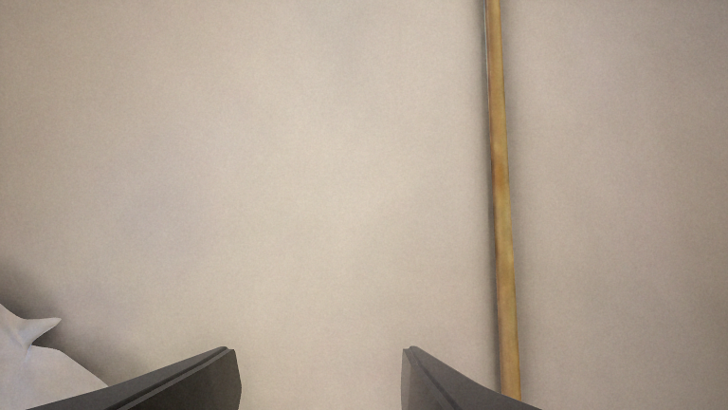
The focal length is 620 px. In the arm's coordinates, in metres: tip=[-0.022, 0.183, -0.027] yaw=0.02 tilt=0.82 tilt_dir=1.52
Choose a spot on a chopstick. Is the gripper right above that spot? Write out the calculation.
Chopstick: at (506, 328)
Spot straight below the gripper: (317, 349)
Offset right in the image ≈ 0.050 m
Offset up in the image ≈ 0.006 m
Image right, in the arm's axes = (cos(yaw), sin(yaw)) = (cos(0.02), sin(0.02)) = (1.000, 0.020)
Image up, in the arm's axes = (-sin(yaw), cos(yaw)) = (-0.020, 1.000)
Move = offset right × image right + offset up × image up = 0.050 × (1.000, 0.020) + 0.006 × (-0.020, 1.000) = (0.050, 0.007) m
Goal = tip + move = (-0.022, 0.183) + (0.050, 0.007) = (0.028, 0.190) m
Distance to move = √(0.050² + 0.007²) = 0.050 m
Lined up (within 0.02 m)? 0.050 ≥ 0.02, so no
